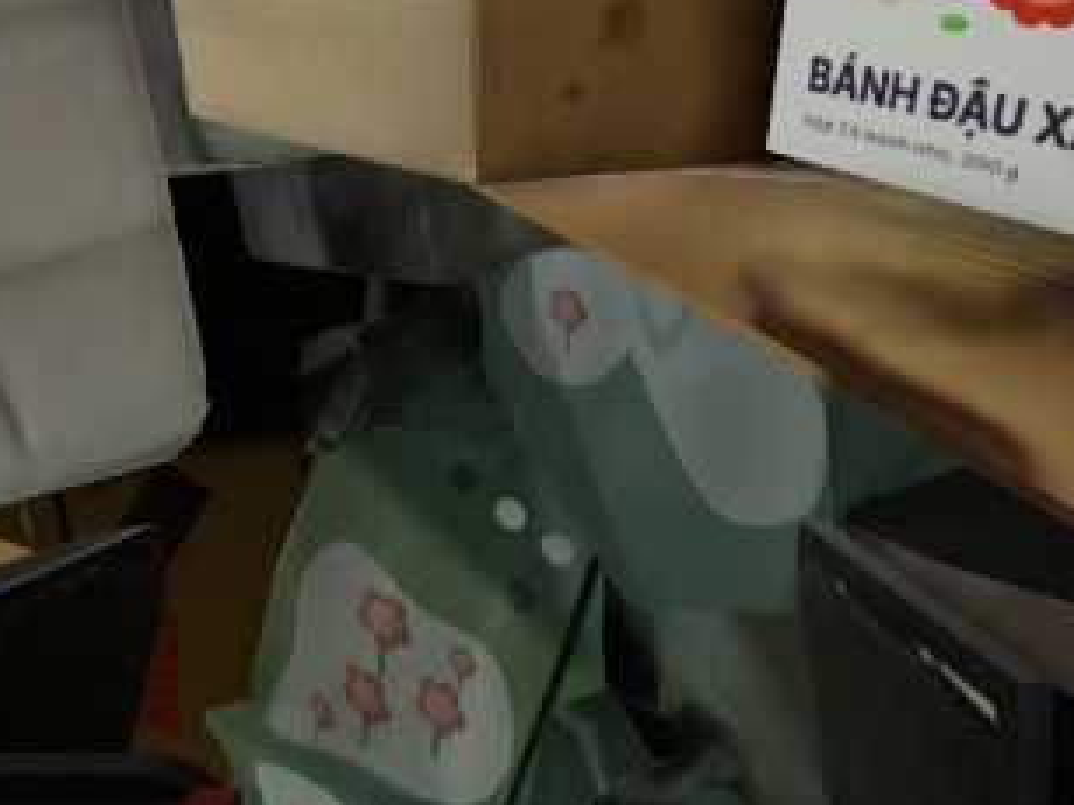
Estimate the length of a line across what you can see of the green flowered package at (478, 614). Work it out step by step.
Actual span: about 27.2 cm
Endpoints: (297, 511), (604, 686)
Span in pixels = sqrt((604 - 297)^2 + (686 - 511)^2) = 353 px
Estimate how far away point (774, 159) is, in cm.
42.9
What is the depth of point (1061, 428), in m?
0.248
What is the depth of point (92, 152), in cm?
45.0
